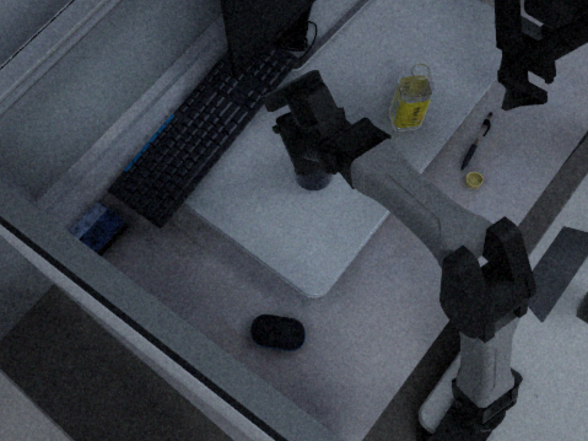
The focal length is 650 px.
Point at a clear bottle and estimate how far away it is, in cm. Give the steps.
Location: (415, 87)
Edges: (395, 91), (430, 101)
Size in the image = sqrt((430 - 395)**2 + (101 - 91)**2) = 36 px
Actual size ~ 6.3 cm
Depth = focal length * actual size / size in the image = 650 * 6.3 / 36 = 113.8 cm
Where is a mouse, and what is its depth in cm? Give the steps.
Location: (279, 329)
Edges: (250, 328), (305, 337)
Size in the image = sqrt((305 - 250)**2 + (337 - 328)**2) = 56 px
Actual size ~ 9.5 cm
Depth = focal length * actual size / size in the image = 650 * 9.5 / 56 = 110.3 cm
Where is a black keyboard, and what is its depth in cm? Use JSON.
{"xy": [176, 156], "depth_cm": 122.3}
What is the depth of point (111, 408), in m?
1.860
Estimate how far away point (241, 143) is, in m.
1.242
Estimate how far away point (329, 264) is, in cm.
113.5
